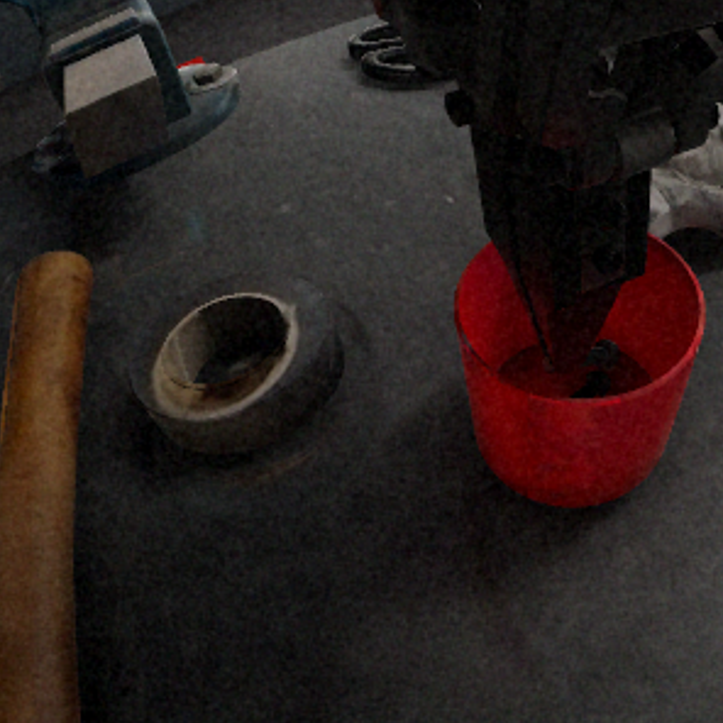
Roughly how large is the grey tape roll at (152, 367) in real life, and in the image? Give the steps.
Actual size ≈ 5.8 cm
Opposite edges: (144, 410), (332, 316)
Apparent size = √((332 - 144)² + (410 - 316)²) = 210 px
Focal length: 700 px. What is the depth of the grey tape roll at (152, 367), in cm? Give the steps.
Depth = focal length × actual size / apparent size = 700 × 5.8 / 210 = 19.3 cm
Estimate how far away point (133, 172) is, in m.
0.316
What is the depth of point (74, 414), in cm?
20.3
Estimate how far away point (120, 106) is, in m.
0.242
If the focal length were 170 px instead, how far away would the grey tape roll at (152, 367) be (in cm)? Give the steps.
Depth = focal length × actual size / apparent size = 170 × 5.8 / 210 = 4.7 cm
